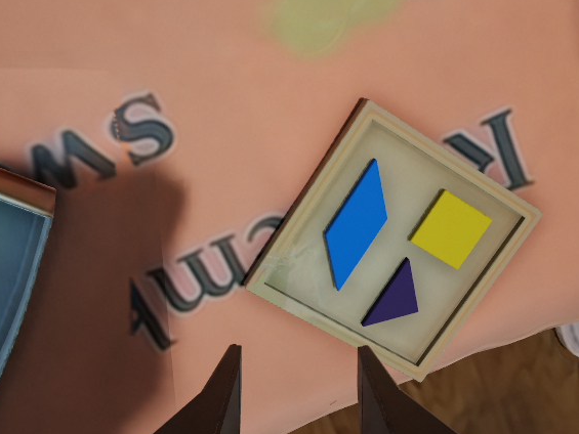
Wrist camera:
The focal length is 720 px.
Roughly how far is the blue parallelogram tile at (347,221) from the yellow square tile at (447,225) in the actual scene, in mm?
I'd say 49 mm.
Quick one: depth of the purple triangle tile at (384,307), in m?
It's about 0.357 m away.
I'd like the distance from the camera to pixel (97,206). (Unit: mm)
About 328 mm from the camera.
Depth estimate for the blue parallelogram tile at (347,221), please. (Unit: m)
It's 0.341 m away.
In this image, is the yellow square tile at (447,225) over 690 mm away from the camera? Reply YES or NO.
NO.
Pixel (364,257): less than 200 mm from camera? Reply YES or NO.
NO.
